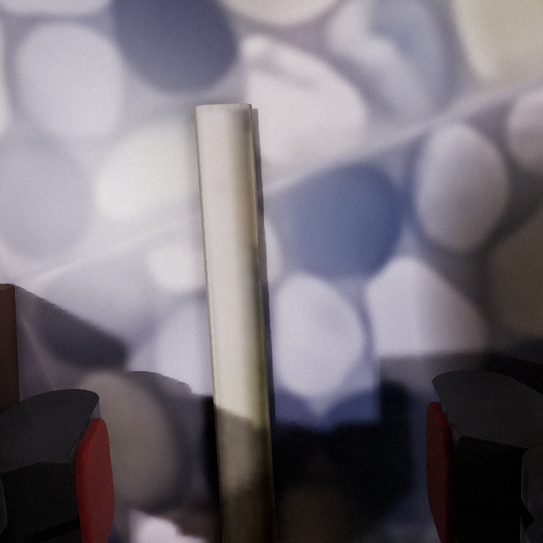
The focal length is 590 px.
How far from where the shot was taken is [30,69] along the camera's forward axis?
0.206m

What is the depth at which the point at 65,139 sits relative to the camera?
209mm

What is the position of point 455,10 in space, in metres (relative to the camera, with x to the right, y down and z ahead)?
(0.064, -0.090, 0.205)

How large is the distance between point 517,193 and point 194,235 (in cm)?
11.6

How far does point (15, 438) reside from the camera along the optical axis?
0.508 feet

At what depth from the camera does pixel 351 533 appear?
0.222 meters

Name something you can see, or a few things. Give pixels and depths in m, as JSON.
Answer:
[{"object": "thin tan stick", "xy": [237, 366], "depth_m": 0.206}]

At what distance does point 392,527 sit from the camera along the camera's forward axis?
222mm

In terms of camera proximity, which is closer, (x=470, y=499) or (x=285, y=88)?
(x=470, y=499)

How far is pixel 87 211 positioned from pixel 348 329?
10.3cm

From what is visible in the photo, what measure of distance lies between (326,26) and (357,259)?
3.21 inches

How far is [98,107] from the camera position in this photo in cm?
20.8

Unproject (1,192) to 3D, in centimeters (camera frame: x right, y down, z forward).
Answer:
(-9.6, -2.8, 21.0)

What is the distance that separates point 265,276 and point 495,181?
0.289ft

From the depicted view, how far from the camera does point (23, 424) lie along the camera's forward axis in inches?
6.42

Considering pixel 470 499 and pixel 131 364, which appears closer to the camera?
pixel 470 499

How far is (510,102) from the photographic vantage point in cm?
20.7
